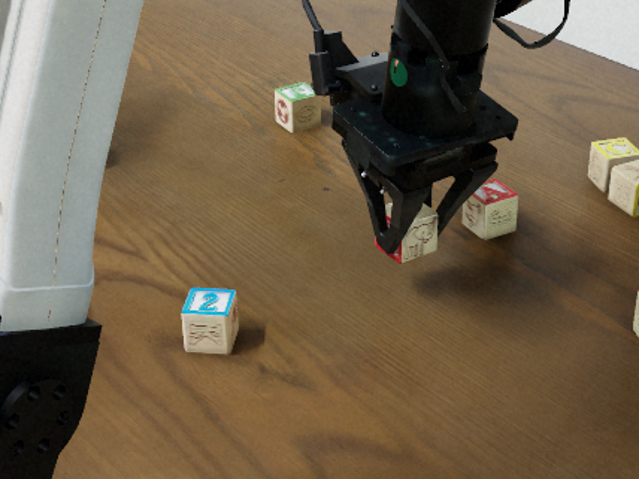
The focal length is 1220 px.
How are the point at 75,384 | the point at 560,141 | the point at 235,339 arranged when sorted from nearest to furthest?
the point at 75,384, the point at 235,339, the point at 560,141

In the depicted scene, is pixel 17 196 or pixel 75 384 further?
pixel 75 384

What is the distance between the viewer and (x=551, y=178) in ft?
3.156

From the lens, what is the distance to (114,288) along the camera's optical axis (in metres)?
0.839

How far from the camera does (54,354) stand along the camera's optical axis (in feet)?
1.613

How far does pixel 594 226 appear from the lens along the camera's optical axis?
0.898 m

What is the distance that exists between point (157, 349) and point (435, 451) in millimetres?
197

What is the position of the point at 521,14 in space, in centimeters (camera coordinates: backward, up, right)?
(-133.0, 24.7, 22.2)

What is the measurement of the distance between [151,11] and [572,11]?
444 mm

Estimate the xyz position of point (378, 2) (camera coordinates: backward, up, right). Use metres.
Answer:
(-1.306, 0.255, 0.063)

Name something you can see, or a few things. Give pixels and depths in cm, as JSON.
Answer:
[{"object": "letter block", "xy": [496, 197], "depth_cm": 87.9}]

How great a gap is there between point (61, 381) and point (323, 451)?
0.228 meters

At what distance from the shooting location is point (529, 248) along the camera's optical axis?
87.3cm

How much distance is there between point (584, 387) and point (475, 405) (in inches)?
2.74

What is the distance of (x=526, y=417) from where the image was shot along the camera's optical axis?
2.339 ft

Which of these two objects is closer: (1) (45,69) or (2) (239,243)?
(1) (45,69)

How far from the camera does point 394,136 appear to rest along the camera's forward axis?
0.728 metres

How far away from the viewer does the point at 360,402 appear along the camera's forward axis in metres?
0.728
